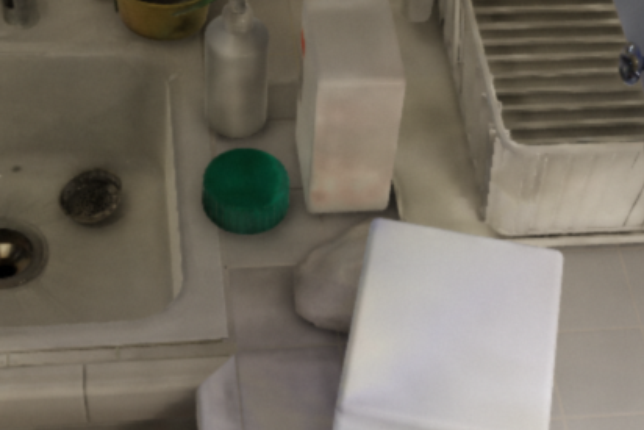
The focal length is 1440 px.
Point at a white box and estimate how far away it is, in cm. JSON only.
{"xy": [347, 143], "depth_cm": 154.4}
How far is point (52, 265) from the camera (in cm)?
182.3
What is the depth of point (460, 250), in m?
1.36
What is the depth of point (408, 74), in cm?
177.2
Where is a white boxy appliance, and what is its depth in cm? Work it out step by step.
Pixel: (460, 324)
Edges: (343, 366), (551, 402)
Size in the image = √((551 - 343)² + (402 - 366)²) = 211 px
True size ≈ 18.5 cm
Distance from the camera = focal length · true size / size in the image = 1440 · 18.5 / 211 = 126.3 cm
